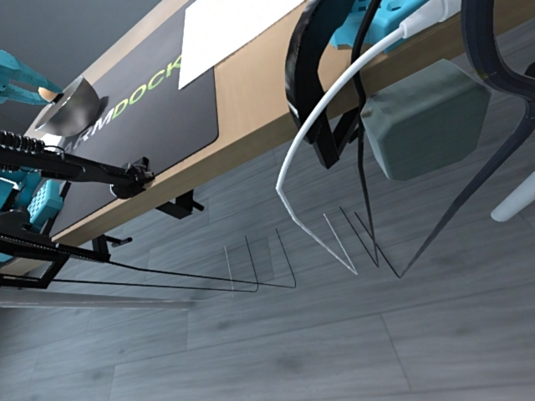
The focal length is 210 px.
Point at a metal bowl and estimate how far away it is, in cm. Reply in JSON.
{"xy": [73, 120], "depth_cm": 34.1}
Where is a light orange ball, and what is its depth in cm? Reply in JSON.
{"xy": [55, 100], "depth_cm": 34.8}
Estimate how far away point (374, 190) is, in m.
0.84
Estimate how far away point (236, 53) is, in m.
0.23
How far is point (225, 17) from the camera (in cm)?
28.4
